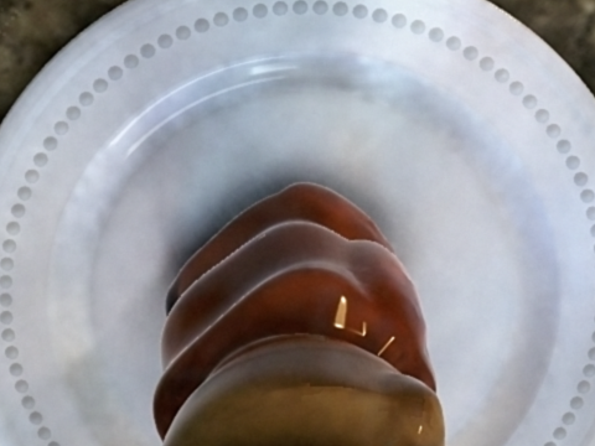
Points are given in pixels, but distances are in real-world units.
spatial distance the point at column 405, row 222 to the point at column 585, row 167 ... 49 mm.
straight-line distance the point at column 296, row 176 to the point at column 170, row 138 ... 36 mm.
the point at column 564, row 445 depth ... 259 mm.
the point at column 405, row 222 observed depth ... 245 mm.
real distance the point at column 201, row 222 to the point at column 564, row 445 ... 121 mm.
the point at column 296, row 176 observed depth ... 240 mm.
